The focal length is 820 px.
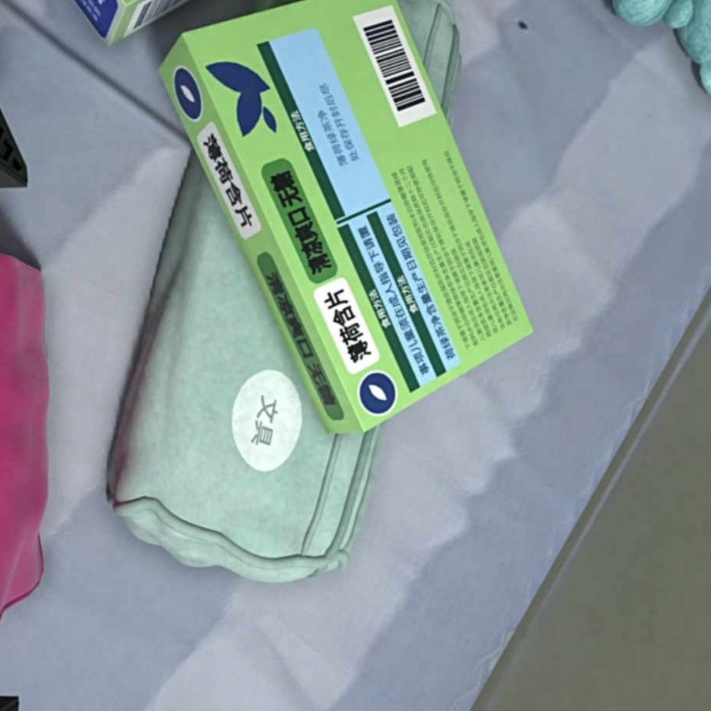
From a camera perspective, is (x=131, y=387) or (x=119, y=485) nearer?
(x=119, y=485)

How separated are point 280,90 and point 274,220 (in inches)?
1.51

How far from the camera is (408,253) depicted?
25.5 centimetres

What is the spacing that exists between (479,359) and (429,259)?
36 mm

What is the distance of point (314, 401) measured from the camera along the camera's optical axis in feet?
0.849

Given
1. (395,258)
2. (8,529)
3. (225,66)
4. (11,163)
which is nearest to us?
(11,163)

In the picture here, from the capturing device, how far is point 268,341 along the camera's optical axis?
0.839 feet

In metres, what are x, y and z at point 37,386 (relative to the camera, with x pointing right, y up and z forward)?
(-0.090, -0.009, 0.229)

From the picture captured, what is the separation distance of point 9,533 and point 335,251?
118mm

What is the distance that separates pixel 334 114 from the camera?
247 millimetres

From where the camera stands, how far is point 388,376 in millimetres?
247

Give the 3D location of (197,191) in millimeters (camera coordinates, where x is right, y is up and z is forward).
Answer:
(-51, 53, 264)

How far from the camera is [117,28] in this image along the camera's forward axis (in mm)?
263

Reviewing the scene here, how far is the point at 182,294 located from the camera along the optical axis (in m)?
0.252

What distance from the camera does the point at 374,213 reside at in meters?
0.250

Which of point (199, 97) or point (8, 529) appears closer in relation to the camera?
point (8, 529)
